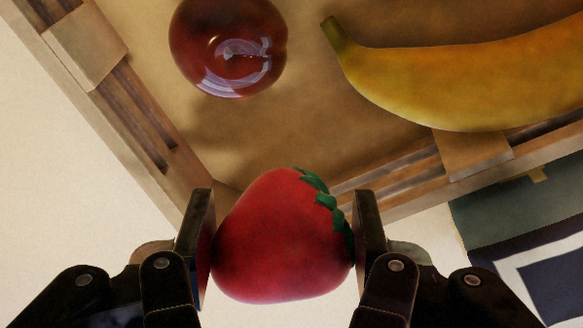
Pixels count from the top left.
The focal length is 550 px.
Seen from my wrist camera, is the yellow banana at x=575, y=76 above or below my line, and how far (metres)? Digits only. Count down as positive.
-0.026
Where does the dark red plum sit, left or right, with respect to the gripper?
left
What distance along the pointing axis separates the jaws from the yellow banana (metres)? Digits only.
0.065
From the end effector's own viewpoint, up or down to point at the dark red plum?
up
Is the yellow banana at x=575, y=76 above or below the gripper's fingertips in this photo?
Above
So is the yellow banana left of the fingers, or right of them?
right
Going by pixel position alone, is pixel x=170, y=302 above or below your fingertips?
Below
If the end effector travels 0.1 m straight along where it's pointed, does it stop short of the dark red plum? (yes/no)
No
